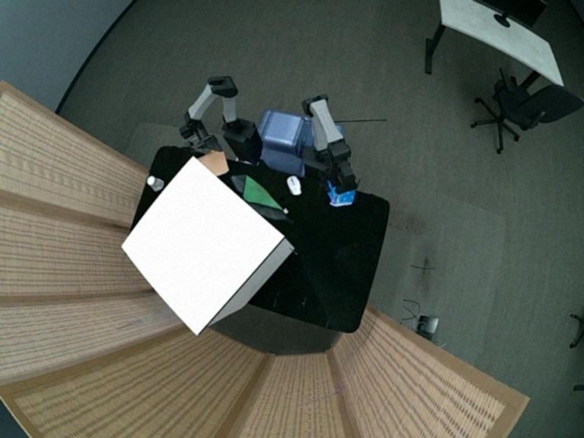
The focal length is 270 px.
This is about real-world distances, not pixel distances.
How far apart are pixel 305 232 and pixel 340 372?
0.834m

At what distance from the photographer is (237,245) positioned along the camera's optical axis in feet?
2.466

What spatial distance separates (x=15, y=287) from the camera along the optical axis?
707 mm

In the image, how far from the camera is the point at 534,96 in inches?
47.56

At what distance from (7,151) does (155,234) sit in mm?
952

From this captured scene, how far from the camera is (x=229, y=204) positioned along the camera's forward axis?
0.777 m

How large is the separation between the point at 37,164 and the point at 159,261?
0.985m

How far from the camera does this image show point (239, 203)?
2.541ft

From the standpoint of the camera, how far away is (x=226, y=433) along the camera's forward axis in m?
0.794

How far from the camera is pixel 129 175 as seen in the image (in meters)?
1.736

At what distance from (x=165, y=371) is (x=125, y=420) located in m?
0.454

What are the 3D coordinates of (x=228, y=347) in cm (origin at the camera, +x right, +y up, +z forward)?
(-45.0, -90.9, 171.6)

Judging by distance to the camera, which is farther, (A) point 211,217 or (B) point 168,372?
(B) point 168,372

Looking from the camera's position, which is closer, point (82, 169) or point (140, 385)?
point (140, 385)

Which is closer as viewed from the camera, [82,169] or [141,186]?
[82,169]

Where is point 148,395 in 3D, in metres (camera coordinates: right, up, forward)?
(-0.581, -0.717, 0.811)

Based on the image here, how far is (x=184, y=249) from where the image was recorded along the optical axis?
2.503ft
